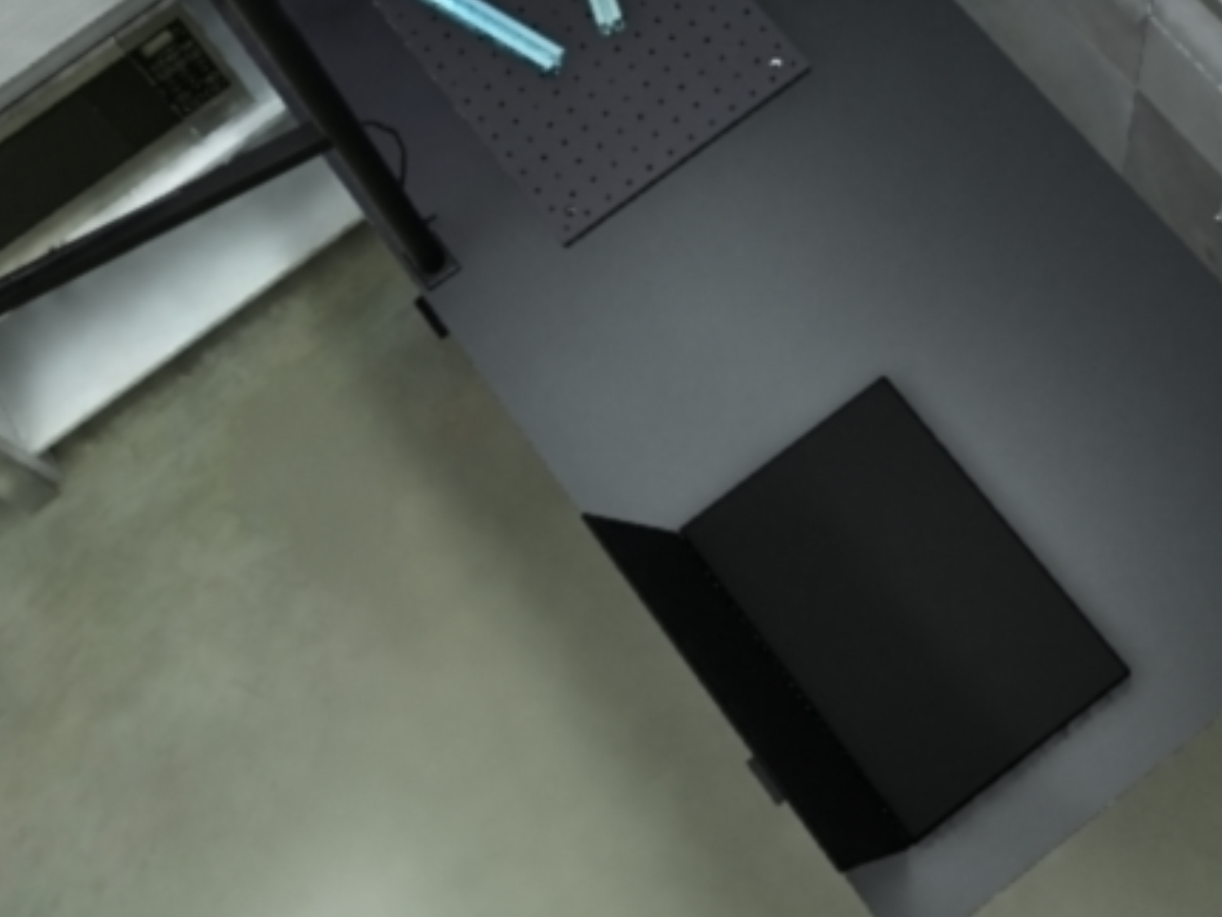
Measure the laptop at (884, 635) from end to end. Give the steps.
Physical size ≈ 33.8 cm
Opposite edges: (763, 467), (993, 784)
Size in pixels = √((993 - 763)² + (784 - 467)²) = 392 px
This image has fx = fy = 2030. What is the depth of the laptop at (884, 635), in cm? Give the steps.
Distance from the camera = focal length · physical size / size in pixels = 2030 · 33.8 / 392 = 175.0 cm
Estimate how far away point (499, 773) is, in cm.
274.3
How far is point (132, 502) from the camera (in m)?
2.985
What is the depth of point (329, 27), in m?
2.132
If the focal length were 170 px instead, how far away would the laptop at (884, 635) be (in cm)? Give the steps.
Distance from the camera = focal length · physical size / size in pixels = 170 · 33.8 / 392 = 14.7 cm
